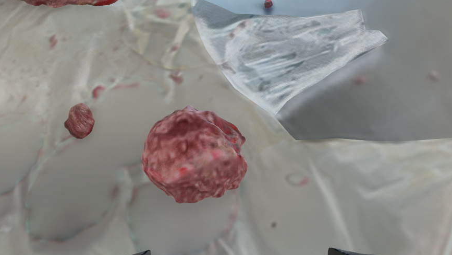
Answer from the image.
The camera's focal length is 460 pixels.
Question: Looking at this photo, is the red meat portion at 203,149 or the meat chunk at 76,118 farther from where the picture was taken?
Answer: meat chunk

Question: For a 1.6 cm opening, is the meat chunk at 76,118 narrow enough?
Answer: No

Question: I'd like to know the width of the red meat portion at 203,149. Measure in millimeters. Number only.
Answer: 79

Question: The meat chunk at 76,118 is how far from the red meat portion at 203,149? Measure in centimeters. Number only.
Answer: 13.5

